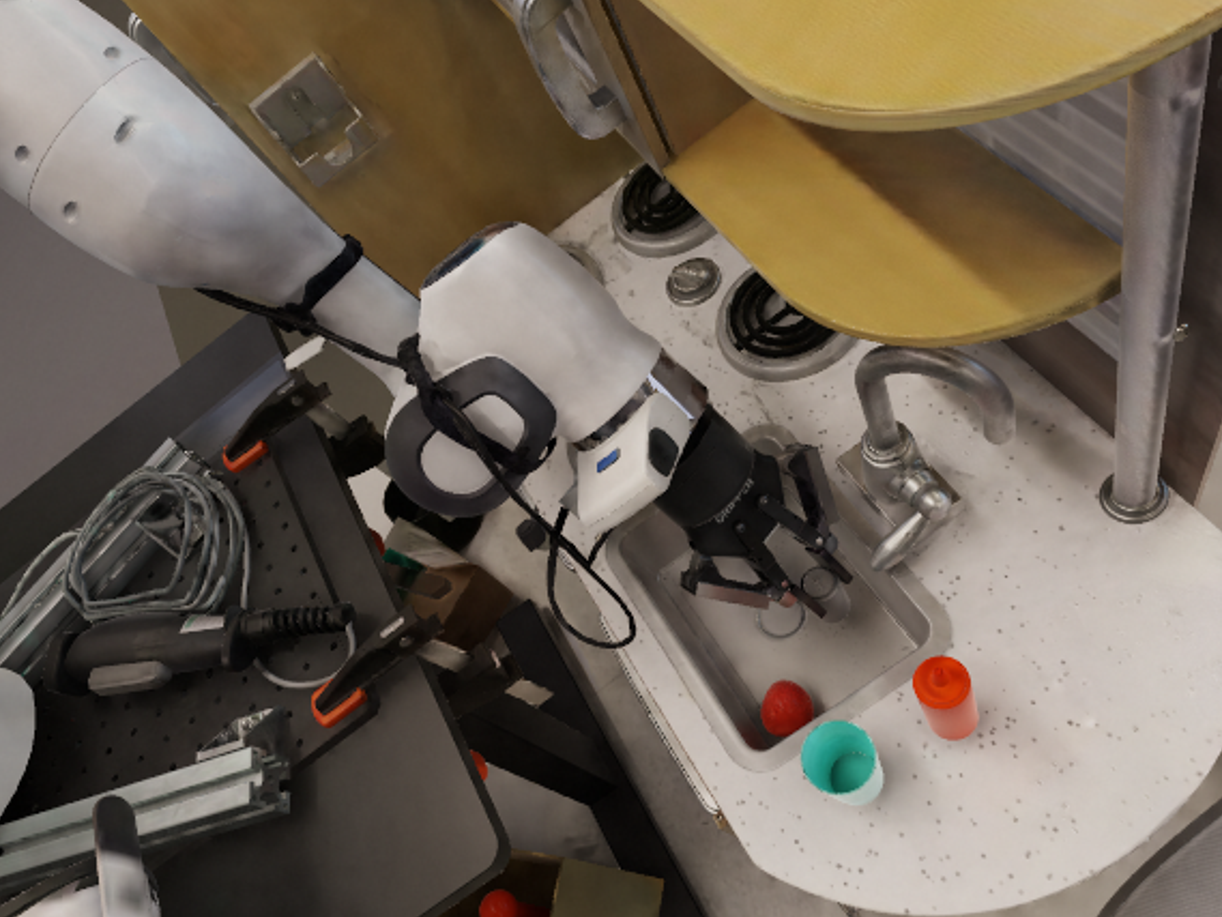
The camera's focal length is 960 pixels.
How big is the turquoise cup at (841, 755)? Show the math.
True size ≈ 5.2 cm
Opposite edges: (841, 719), (841, 803)
Apparent size = 803 − 719 = 84 px
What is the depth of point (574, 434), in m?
0.600
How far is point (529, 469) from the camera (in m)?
0.587
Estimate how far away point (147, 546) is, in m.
0.790
